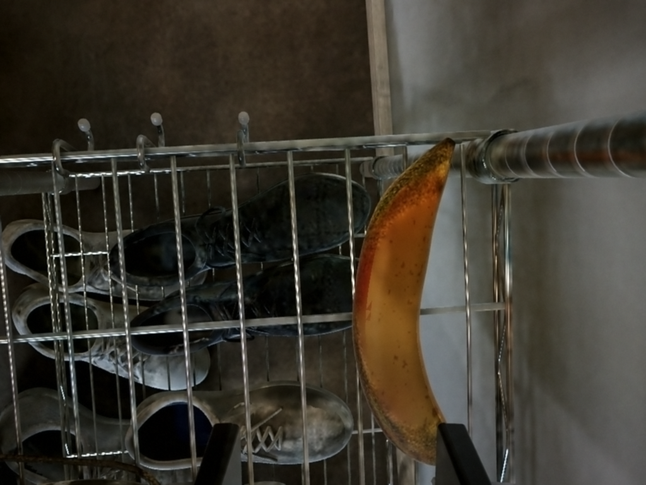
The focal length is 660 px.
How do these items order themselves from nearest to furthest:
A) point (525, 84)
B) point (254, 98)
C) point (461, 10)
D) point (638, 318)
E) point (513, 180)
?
point (638, 318), point (513, 180), point (525, 84), point (461, 10), point (254, 98)

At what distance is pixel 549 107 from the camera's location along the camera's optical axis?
1.224 ft

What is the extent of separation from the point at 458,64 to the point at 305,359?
533 mm

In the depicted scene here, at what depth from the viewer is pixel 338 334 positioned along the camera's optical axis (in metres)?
0.945

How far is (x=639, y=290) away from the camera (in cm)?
29.7

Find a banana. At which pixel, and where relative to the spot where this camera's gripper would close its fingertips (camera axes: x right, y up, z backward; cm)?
(390, 292), offset (2.9, 3.1, -14.3)

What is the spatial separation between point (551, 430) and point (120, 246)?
11.11 inches

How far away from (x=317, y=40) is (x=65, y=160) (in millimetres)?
622

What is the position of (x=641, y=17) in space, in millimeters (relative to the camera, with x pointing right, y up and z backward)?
(133, 94, -275)

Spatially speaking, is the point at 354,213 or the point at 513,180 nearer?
the point at 513,180

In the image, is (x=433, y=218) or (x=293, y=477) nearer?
(x=433, y=218)

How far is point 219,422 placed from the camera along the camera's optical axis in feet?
2.265

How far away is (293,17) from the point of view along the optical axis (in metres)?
0.897

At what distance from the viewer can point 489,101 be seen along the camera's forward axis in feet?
1.547

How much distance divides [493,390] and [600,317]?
203mm

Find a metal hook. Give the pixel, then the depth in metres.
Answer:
[55,159], 0.329 metres

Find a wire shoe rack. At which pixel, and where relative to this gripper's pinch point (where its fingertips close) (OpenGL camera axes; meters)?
(621, 142), offset (0.091, 0.087, -0.031)

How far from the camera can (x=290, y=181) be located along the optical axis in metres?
0.342

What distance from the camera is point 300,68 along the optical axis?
2.968ft

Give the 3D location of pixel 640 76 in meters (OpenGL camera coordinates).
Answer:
(0.135, 0.071, -0.280)
